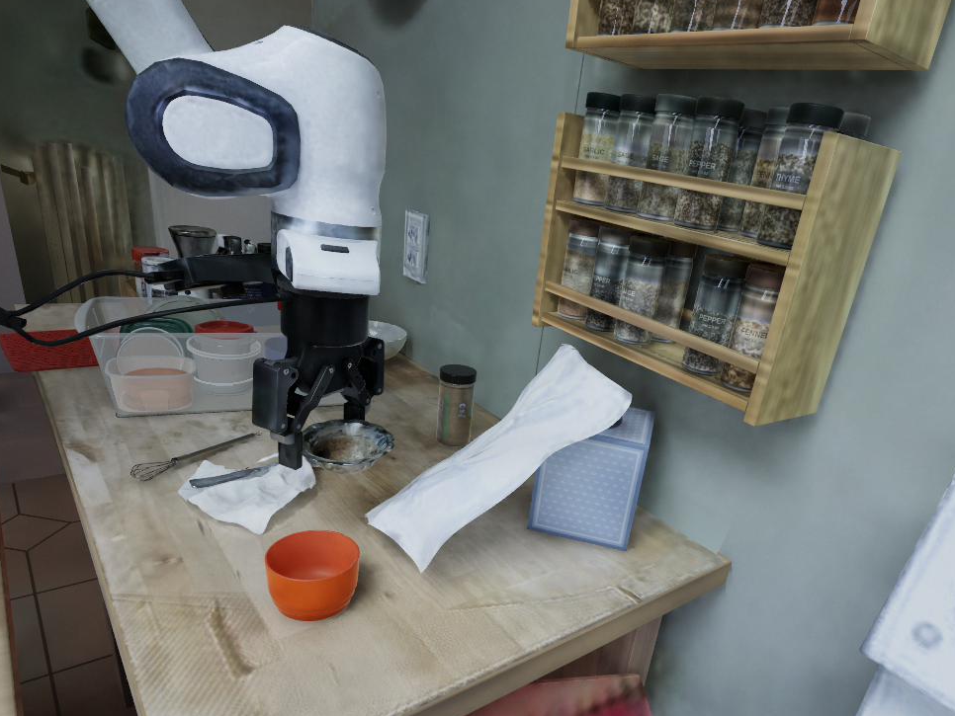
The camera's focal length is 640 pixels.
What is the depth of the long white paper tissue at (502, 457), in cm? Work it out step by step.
Actual span ≈ 25.5 cm
Endpoints: (400, 546), (601, 372)
Span in the image = √((601 − 400)² + (546 − 372)²) = 266 px
Depth = focal length × actual span / span in the image = 640 × 25.5 / 266 = 61.4 cm
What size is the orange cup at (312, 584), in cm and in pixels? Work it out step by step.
Actual span ≈ 8.2 cm
Endpoints: (312, 530), (312, 621)
Span in the image = 621 − 530 = 91 px
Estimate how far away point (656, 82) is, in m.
0.688
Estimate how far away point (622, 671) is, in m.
0.770
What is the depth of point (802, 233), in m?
0.480
